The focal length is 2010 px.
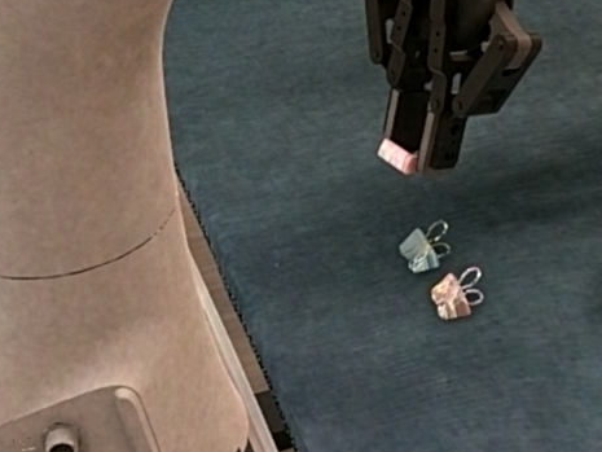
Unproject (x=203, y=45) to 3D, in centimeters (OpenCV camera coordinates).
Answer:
(-6.4, -11.9, 132.7)

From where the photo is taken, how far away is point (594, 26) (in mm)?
1297

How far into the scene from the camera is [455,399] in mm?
1006

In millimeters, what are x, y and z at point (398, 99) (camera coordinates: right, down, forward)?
(54, -70, 1107)

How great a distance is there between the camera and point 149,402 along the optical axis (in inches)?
35.41

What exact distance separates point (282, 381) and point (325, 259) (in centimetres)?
10.4

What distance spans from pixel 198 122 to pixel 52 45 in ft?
1.51

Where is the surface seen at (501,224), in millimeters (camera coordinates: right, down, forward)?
(113, -1, 1125)

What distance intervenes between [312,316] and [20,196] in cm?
27.0

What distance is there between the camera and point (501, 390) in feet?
3.31

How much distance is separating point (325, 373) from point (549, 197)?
19.2 cm

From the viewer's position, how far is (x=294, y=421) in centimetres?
100.8

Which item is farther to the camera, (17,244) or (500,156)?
(500,156)

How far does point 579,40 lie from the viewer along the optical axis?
4.211 ft

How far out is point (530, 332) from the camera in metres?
1.04

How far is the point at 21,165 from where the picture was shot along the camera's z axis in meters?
0.83

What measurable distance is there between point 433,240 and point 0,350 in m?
0.30

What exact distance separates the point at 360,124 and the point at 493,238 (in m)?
0.15

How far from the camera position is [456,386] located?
101.4 cm
